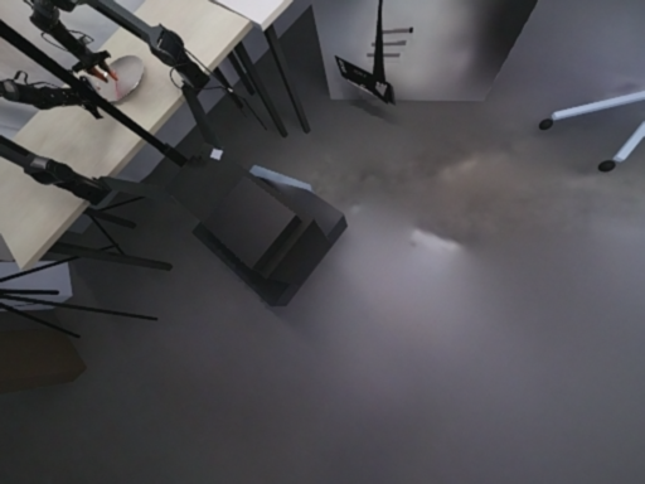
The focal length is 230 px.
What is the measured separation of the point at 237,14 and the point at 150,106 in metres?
0.562

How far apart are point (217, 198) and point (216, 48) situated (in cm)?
67.4

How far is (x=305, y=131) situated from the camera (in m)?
1.693

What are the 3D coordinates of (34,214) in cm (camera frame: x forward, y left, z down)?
(98.8, 121.4, -11.4)

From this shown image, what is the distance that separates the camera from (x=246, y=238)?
773 mm

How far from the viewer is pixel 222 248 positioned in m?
1.316

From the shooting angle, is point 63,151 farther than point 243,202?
Yes

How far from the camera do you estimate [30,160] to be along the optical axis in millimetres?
730

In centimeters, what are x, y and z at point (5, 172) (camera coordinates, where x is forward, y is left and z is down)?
(110.3, 149.2, -32.9)

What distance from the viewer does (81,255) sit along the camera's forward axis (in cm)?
115.6

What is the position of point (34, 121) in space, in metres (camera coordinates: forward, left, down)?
(1.156, 1.421, -0.594)

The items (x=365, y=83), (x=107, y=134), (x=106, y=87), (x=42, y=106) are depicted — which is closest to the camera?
(x=42, y=106)

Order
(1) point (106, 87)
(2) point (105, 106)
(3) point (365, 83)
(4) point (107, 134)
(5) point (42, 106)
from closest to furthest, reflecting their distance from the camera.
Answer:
(2) point (105, 106), (5) point (42, 106), (4) point (107, 134), (1) point (106, 87), (3) point (365, 83)

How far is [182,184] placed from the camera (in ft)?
3.206

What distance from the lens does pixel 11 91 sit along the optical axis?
0.701 metres

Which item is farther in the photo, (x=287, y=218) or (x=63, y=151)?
(x=63, y=151)

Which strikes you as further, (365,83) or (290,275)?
(365,83)

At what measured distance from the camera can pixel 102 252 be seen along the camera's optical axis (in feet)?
4.072

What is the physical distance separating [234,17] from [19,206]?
1257 mm

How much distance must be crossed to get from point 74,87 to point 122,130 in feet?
1.344

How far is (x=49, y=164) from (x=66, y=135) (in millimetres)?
504

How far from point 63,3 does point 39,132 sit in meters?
0.747

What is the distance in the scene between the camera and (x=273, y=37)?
1.098 metres
